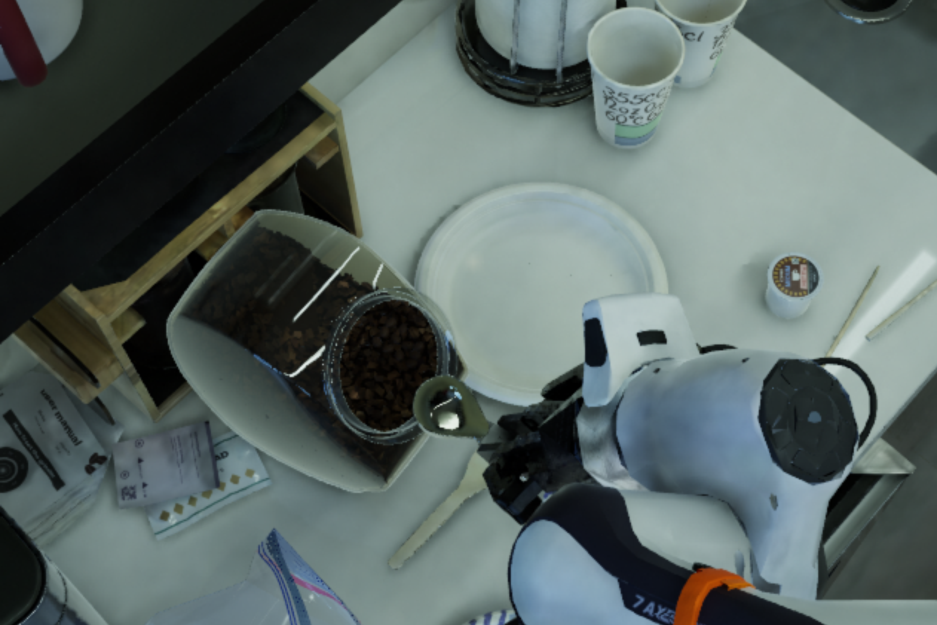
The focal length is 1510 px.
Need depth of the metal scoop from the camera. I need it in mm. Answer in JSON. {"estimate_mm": 1138}
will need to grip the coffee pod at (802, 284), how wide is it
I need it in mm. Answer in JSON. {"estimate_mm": 48}
